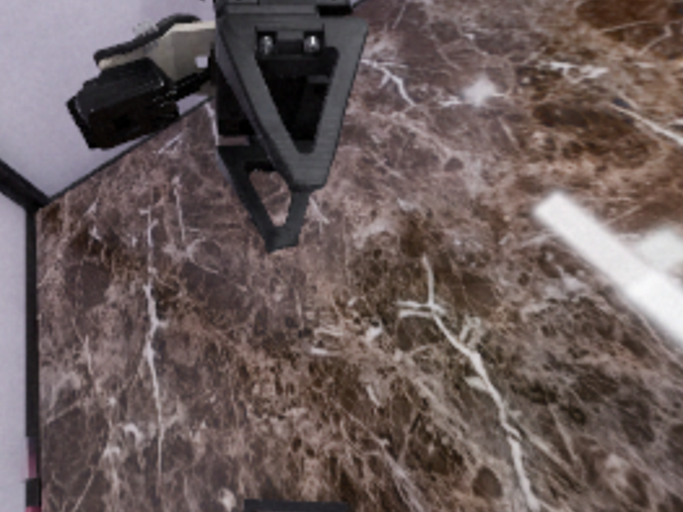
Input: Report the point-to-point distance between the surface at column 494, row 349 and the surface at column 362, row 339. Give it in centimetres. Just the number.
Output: 8.9
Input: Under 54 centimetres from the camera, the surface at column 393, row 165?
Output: yes
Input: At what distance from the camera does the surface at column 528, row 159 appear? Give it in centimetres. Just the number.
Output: 39.4
